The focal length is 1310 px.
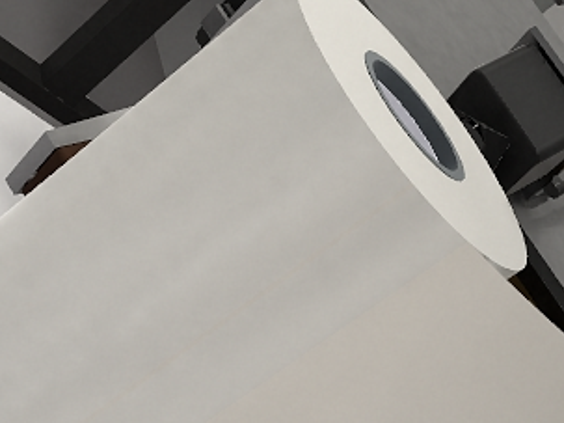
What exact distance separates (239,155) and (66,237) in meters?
0.035

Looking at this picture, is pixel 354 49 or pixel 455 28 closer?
pixel 354 49

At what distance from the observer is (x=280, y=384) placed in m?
0.213

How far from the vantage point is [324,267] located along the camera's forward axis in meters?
0.200

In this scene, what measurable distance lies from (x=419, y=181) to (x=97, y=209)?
53 mm

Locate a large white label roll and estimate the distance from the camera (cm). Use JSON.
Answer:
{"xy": [347, 369], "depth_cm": 21.2}

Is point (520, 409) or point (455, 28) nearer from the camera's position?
point (520, 409)

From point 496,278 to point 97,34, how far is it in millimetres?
1973

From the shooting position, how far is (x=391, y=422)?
0.222 metres

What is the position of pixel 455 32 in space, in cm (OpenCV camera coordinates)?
(4.3, -4.5, 33.1)

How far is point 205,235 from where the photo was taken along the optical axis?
20.3cm

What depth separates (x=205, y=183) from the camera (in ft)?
0.666

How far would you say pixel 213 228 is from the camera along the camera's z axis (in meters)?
0.202

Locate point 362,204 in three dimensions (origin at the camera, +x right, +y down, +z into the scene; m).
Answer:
(0.012, -0.001, 0.196)

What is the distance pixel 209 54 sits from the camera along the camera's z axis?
0.215 m

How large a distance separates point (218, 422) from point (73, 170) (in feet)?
0.163

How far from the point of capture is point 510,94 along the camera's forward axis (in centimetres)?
27.3

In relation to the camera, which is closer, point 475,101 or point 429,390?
point 429,390
